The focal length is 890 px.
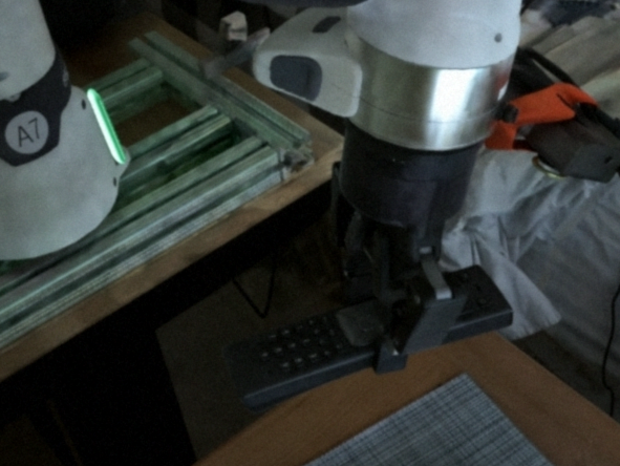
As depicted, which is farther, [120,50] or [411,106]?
[120,50]

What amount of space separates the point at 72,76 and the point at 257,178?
0.31 m

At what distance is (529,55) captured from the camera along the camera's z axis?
524 mm

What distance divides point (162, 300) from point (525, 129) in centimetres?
45.0

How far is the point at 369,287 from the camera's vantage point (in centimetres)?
59.2

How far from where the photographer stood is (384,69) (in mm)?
425

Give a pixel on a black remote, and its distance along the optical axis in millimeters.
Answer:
(278, 352), 564 millimeters

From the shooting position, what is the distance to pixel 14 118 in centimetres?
66.0

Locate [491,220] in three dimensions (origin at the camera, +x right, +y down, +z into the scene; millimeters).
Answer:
(216, -14, 1057)

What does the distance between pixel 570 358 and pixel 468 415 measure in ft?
2.80

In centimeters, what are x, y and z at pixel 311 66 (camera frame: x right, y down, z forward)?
(0.1, -8.5, 45.4)

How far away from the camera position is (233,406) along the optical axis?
1537mm

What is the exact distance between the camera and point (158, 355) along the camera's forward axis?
87.8 cm

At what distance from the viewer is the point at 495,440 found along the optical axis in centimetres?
73.6

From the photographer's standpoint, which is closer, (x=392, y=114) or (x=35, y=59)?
(x=392, y=114)

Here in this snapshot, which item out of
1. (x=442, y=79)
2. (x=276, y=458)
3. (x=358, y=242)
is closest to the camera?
(x=442, y=79)

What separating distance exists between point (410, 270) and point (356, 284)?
90 millimetres

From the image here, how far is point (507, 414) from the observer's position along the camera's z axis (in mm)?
755
